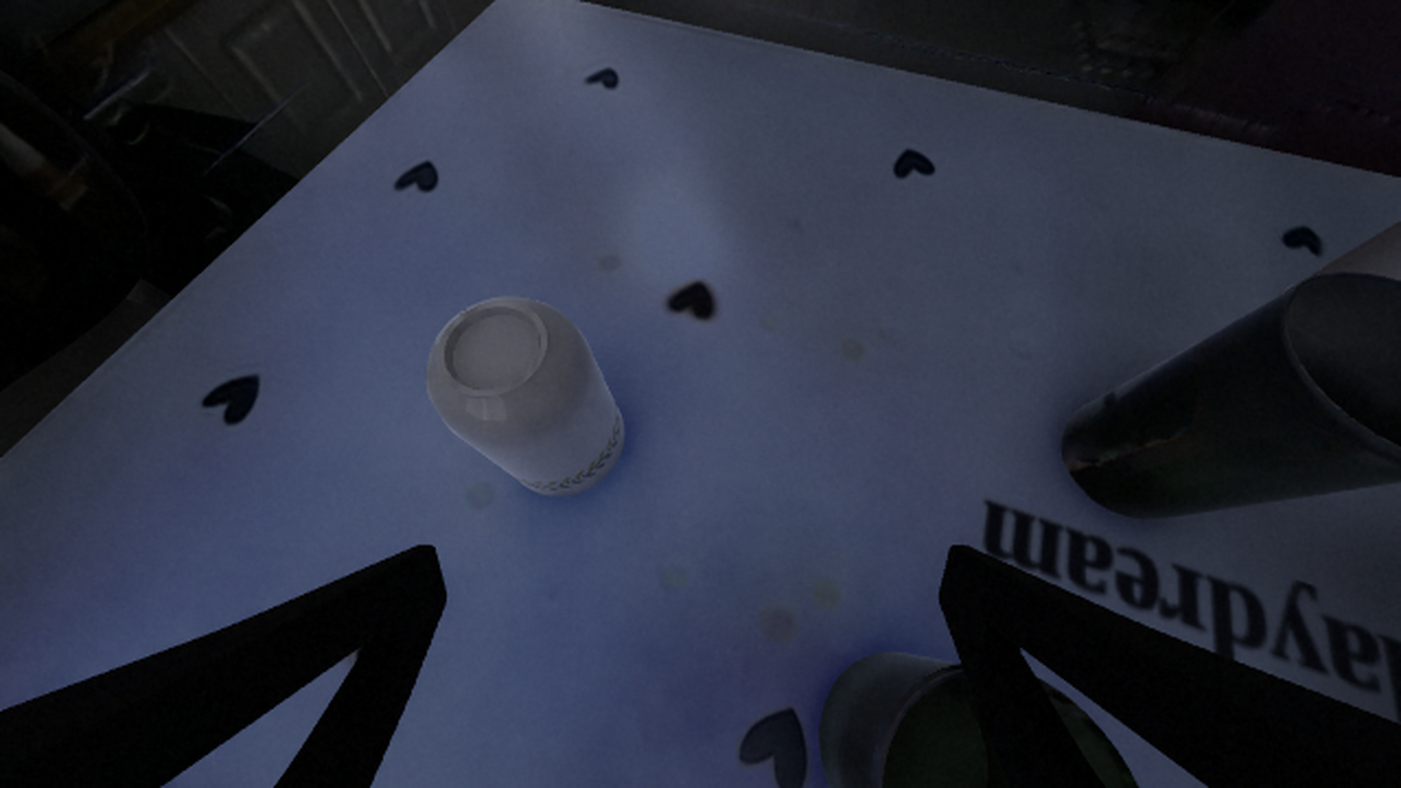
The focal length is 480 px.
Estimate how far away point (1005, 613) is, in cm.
7.5
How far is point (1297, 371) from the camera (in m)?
0.149
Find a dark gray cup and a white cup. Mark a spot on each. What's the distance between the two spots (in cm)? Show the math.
Dark gray cup: at (1259, 425), depth ≈ 16.2 cm
White cup: at (541, 416), depth ≈ 16.7 cm
Gap across the image ≈ 24.6 cm
Depth gap = 16.7 − 16.2 = 0.5 cm
Distance = √(gap across the image² + depth gap²) = √(24.6² + 0.5²) = 24.6 cm
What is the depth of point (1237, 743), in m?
0.044
